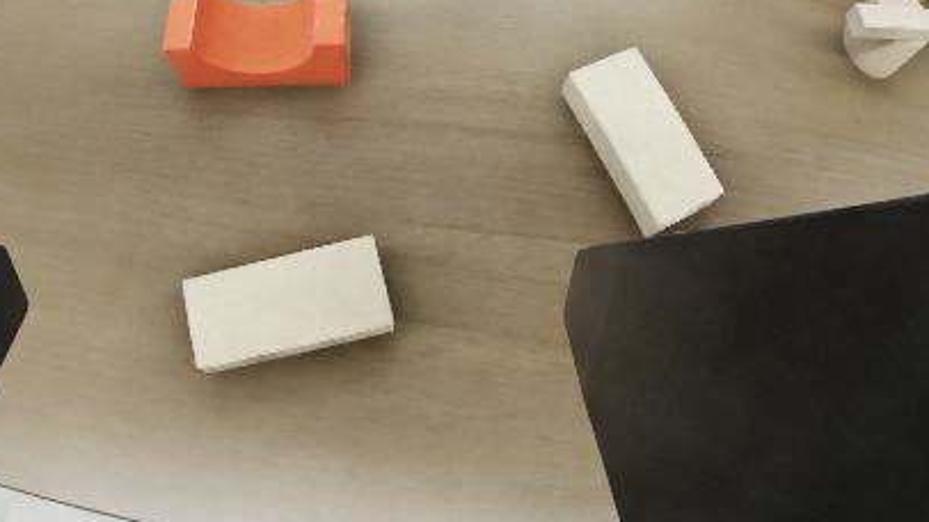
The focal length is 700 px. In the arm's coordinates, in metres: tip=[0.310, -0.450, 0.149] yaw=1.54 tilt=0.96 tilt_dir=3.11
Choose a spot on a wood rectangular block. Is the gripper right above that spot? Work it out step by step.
Wood rectangular block: pixel (225, 323)
Spot straight below the gripper: (343, 373)
Offset right in the image ~ -0.034 m
Offset up in the image ~ 0.013 m
Image right, in the arm's axes = (cos(yaw), sin(yaw)) = (cos(1.54), sin(1.54)) = (0.031, 1.000)
Image up, in the arm's axes = (-sin(yaw), cos(yaw)) = (-1.000, 0.031)
Move = offset right * image right + offset up * image up = -0.034 * (0.031, 1.000) + 0.013 * (-1.000, 0.031) = (-0.014, -0.034) m
New position = tip + move = (0.310, -0.450) + (-0.014, -0.034) = (0.296, -0.484) m
Distance to move = sqrt((-0.014)**2 + (-0.034)**2) = 0.037 m
Lined up (within 0.02 m)? 0.037 >= 0.02, so no
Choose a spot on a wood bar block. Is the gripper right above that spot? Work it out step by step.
Wood bar block: pixel (891, 26)
Spot straight below the gripper: (343, 373)
Offset right in the image ~ 0.203 m
Offset up in the image ~ 0.112 m
Image right, in the arm's axes = (cos(yaw), sin(yaw)) = (cos(1.54), sin(1.54)) = (0.031, 1.000)
Image up, in the arm's axes = (-sin(yaw), cos(yaw)) = (-1.000, 0.031)
Move = offset right * image right + offset up * image up = 0.203 * (0.031, 1.000) + 0.112 * (-1.000, 0.031) = (-0.106, 0.206) m
New position = tip + move = (0.310, -0.450) + (-0.106, 0.206) = (0.204, -0.244) m
Distance to move = sqrt((-0.106)**2 + 0.206**2) = 0.232 m
Lined up (within 0.02 m)? 0.232 >= 0.02, so no
